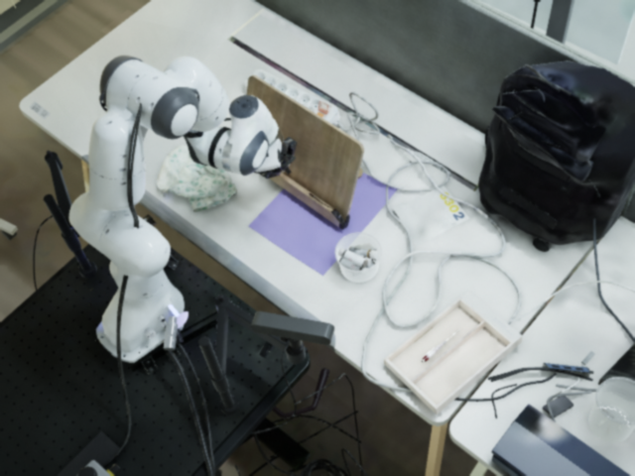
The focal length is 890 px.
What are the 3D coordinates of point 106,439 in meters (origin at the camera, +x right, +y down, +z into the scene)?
(-0.484, 0.463, 2.052)

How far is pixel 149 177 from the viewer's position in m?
2.522

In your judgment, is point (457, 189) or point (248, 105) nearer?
point (248, 105)

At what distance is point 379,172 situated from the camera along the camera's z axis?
247.4 centimetres

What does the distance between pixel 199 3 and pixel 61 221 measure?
108.4 centimetres

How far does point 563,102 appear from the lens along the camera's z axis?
6.592 feet

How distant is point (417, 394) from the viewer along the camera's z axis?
6.844 feet

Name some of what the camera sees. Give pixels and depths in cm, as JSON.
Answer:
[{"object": "black backpack", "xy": [550, 129], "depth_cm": 202.2}, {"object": "light wooden tray", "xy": [468, 353], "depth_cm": 214.3}, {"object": "patterned cloth", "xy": [199, 188], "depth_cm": 244.5}]

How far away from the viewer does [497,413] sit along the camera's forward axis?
207.3 cm

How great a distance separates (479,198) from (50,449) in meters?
1.256

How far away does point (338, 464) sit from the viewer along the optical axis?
2.770 meters

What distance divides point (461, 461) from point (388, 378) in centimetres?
75.4

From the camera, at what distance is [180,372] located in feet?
6.787

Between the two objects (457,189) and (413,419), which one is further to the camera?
(413,419)

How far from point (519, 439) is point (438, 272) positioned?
47.9cm

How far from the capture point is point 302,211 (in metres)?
2.419

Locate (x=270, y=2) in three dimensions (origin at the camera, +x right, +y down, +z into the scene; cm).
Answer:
(-15.1, -75.5, 286.3)

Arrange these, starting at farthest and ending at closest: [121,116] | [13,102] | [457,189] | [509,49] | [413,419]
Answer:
1. [13,102]
2. [413,419]
3. [457,189]
4. [509,49]
5. [121,116]
